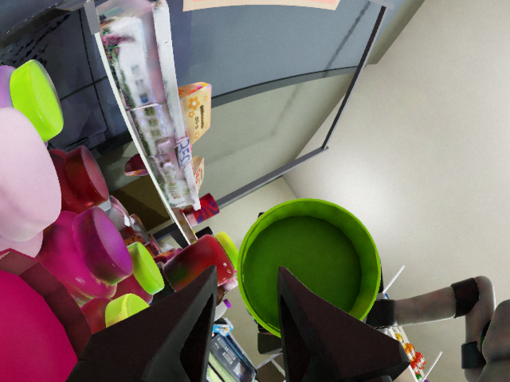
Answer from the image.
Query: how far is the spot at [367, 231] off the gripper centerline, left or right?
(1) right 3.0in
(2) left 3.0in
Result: (1) right 3.0in
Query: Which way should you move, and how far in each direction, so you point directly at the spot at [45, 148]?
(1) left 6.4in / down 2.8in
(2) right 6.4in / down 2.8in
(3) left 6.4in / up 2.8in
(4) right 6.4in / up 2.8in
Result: (3) left 6.4in / up 2.8in
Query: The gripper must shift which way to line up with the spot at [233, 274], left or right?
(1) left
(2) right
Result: (1) left
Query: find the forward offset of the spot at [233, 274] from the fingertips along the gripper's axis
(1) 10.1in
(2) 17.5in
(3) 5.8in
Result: (1) 10.1in
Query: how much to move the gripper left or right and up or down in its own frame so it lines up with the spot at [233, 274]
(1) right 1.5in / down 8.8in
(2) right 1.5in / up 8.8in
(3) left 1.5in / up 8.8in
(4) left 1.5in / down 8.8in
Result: (4) left 1.5in / down 8.8in
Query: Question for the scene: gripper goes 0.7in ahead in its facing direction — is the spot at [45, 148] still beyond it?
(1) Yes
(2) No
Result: (1) Yes
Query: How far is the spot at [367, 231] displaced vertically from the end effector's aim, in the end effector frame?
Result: Up 0.4in
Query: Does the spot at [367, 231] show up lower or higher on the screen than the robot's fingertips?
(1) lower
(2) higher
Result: (2) higher
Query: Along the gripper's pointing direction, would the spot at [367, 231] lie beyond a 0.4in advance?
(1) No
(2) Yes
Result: (2) Yes
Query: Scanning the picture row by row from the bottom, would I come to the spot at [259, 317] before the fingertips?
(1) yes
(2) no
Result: (1) yes
